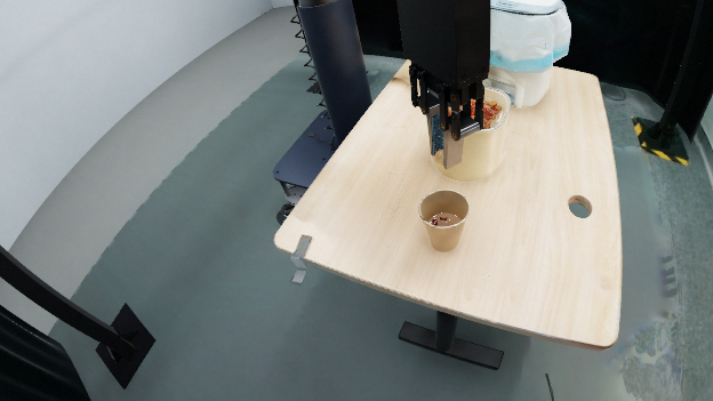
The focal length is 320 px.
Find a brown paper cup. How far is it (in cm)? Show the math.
Location: (459, 211)
Endpoints: (424, 227), (469, 211)
Apparent size = √((469 − 424)² + (227 − 211)²) = 48 px
Physical size ≈ 7.1 cm
Depth = focal length × physical size / apparent size = 320 × 7.1 / 48 = 47.3 cm
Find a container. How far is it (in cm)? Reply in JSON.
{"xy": [493, 95], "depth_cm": 56.0}
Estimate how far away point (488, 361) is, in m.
0.819
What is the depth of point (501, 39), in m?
0.598
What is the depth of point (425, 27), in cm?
26.5
